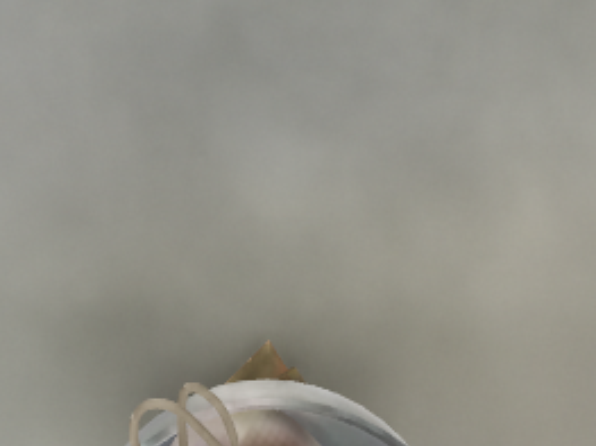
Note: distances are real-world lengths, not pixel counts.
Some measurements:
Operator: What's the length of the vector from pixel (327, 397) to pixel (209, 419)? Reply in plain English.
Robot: A string stretched from pixel (327, 397) to pixel (209, 419) would measure 0.024 m.
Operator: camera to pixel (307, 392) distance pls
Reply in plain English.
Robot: Looking through the camera, pixel (307, 392) is about 0.100 m away.
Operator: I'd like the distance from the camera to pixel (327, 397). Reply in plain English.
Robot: The camera's distance to pixel (327, 397) comes out to 0.101 m.
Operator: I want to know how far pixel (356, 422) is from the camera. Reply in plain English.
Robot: The photo places pixel (356, 422) at a depth of 0.093 m.
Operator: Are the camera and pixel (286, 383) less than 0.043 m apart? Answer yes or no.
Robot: No.
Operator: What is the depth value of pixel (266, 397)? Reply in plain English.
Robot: Pixel (266, 397) has a depth from the camera of 0.094 m.
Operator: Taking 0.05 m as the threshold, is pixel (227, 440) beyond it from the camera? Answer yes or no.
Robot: Yes.
